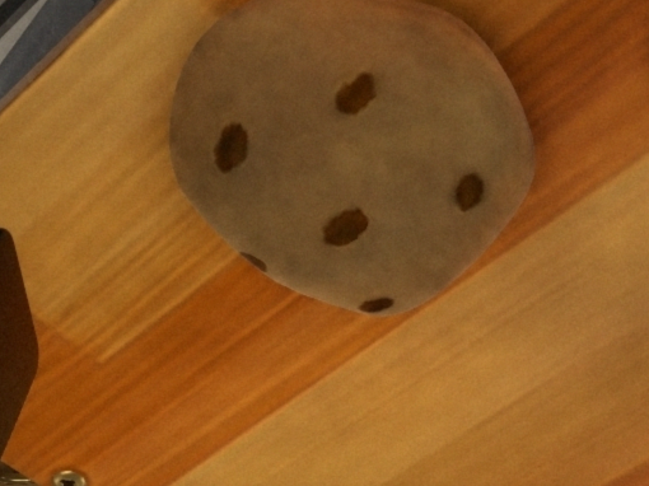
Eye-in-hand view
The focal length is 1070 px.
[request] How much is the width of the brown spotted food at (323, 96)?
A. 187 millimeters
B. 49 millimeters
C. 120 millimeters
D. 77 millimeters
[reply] B. 49 millimeters
